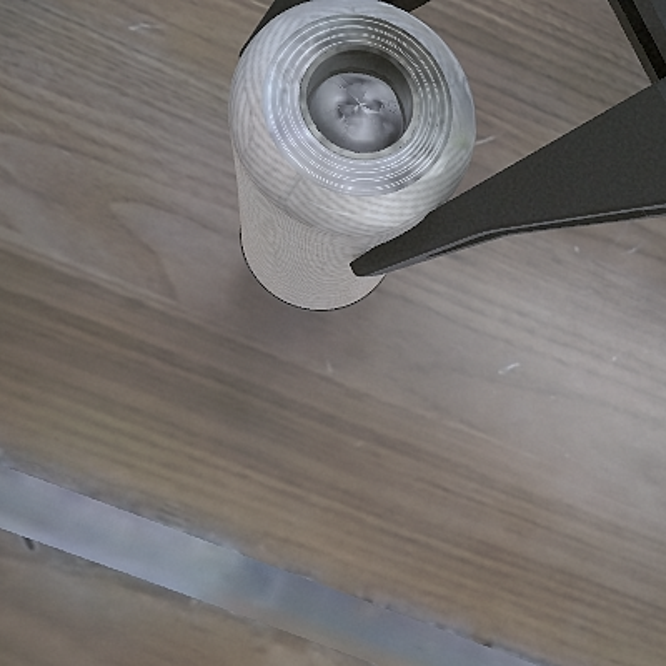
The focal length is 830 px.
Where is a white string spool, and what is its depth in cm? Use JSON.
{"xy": [330, 182], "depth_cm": 15.3}
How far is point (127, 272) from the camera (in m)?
0.28
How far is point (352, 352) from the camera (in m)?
0.30
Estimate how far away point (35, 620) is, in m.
0.26
